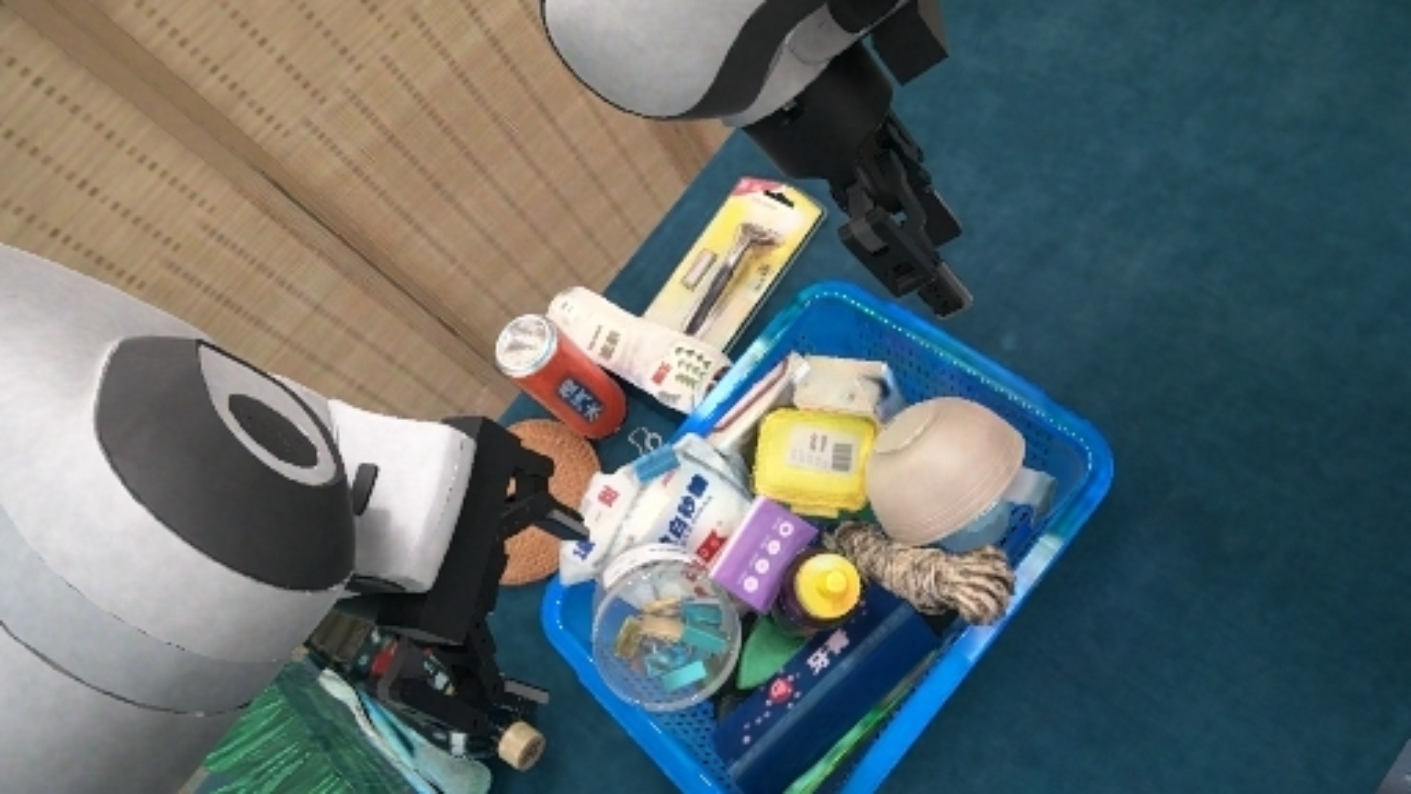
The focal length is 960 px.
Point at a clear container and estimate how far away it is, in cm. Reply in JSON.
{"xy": [629, 561], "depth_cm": 67.2}
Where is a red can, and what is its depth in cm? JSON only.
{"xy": [541, 340], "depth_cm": 76.0}
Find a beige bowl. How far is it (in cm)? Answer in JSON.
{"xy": [916, 483], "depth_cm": 61.5}
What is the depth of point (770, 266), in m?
0.877
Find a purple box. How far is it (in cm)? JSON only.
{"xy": [748, 555], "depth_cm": 63.8}
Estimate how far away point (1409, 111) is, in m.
0.735
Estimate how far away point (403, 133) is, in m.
1.310
